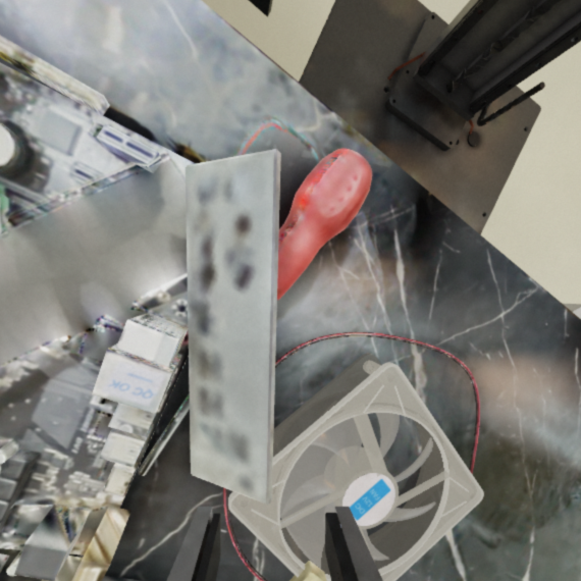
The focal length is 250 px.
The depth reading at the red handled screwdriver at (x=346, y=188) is 13.1 centimeters.
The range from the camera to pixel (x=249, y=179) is 11.3 centimeters.
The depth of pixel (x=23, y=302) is 11.0 centimeters.
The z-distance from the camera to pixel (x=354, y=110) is 55.3 centimeters.
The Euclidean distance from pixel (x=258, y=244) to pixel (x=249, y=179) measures 2.7 centimeters.
